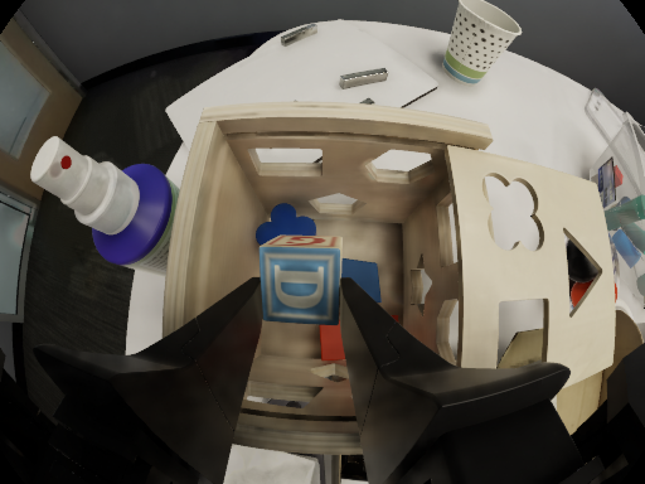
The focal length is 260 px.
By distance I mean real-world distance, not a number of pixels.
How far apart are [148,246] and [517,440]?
12.9 cm

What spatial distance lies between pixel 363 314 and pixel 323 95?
275mm

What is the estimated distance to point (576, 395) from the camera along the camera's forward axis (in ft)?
0.402

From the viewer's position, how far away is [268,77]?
280 millimetres

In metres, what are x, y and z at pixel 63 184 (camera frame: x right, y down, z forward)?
(-0.087, -0.019, 0.057)

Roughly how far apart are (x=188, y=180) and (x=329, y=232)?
0.492 ft

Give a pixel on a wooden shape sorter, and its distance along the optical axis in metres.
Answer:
(412, 203), 0.188 metres

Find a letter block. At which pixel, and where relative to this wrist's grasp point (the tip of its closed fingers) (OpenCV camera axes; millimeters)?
(296,265), offset (0, -10, -10)

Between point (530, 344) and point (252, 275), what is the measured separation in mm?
223

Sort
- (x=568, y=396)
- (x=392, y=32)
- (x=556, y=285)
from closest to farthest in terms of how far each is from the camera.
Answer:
(x=556, y=285) → (x=568, y=396) → (x=392, y=32)

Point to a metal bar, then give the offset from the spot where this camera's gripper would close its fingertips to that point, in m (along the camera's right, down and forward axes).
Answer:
(382,72), offset (0.080, -0.219, 0.162)

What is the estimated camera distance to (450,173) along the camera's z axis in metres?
0.110

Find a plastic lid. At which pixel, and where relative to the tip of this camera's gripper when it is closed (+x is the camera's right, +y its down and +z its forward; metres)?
(588, 110), offset (0.560, -0.290, 0.192)

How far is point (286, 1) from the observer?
1052 mm

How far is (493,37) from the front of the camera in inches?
7.63

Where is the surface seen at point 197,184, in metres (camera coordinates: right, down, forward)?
(-0.050, -0.023, 0.096)

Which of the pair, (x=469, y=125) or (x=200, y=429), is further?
(x=469, y=125)

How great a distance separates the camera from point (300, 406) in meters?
0.193

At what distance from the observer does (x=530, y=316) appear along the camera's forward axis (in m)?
0.216

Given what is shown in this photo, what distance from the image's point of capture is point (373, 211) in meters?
0.209

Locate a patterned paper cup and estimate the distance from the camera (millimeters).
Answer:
(465, 53), 240 millimeters

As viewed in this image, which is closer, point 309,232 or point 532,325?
point 309,232
